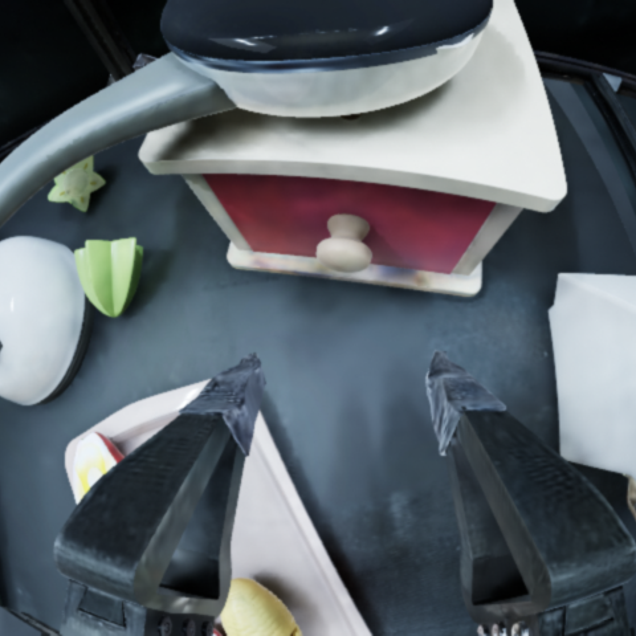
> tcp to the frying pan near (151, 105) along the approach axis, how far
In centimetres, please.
About 2.4 cm, forward only.
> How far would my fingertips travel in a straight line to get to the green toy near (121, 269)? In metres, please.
That's about 0.160 m.
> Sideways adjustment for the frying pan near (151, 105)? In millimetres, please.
I'd say 52 mm to the left.
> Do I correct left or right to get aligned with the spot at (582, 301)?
Easy: right.
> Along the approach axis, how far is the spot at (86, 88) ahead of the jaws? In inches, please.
About 9.8 in.
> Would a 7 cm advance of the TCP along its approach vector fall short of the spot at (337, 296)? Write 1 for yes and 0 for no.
1
